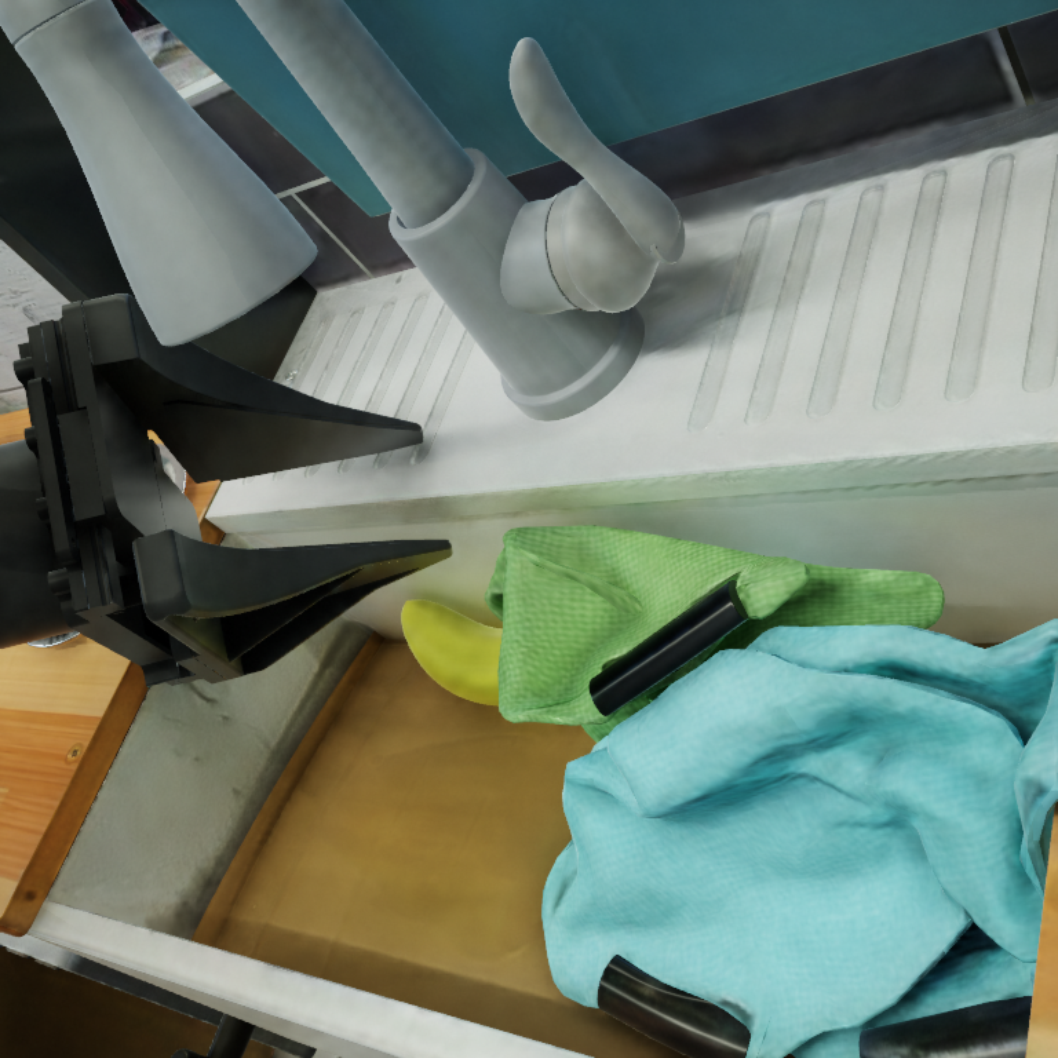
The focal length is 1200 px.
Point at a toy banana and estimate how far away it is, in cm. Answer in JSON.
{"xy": [459, 641], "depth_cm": 45.0}
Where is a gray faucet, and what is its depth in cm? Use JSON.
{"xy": [627, 208], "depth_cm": 30.7}
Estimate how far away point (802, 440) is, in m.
0.31
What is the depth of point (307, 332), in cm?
50.3
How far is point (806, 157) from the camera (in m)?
0.37
